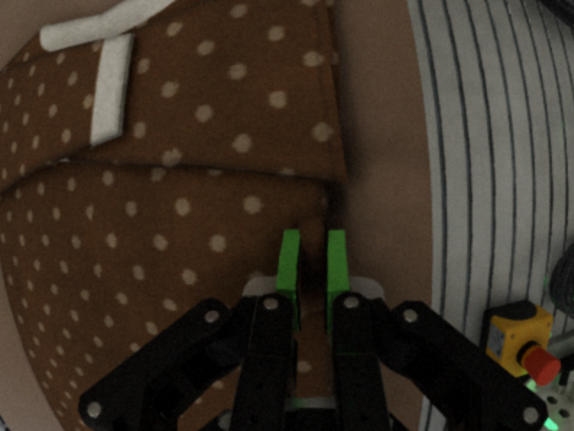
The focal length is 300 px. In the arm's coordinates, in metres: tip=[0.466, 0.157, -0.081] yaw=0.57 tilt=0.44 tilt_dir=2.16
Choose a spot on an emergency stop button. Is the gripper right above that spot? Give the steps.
Emergency stop button: pixel (521, 344)
Spot straight below the gripper: (313, 243)
Gap right in the image ≈ 0.215 m
Gap up in the image ≈ -0.135 m
Image right, in the arm's axes = (cos(yaw), sin(yaw)) = (cos(0.57), sin(0.57)) = (0.842, 0.540)
Image up, in the arm's axes = (-sin(yaw), cos(yaw)) = (-0.540, 0.842)
Move = gap right * image right + gap up * image up = 0.215 * (0.842, 0.540) + (-0.135) * (-0.540, 0.842) = (0.254, 0.002) m
Target = tip + move = (0.466, 0.157) + (0.254, 0.002) = (0.720, 0.159) m
Length of the move = sqrt(0.254^2 + 0.002^2) = 0.254 m
Lined up (within 0.02 m)? 0.254 >= 0.02, so no
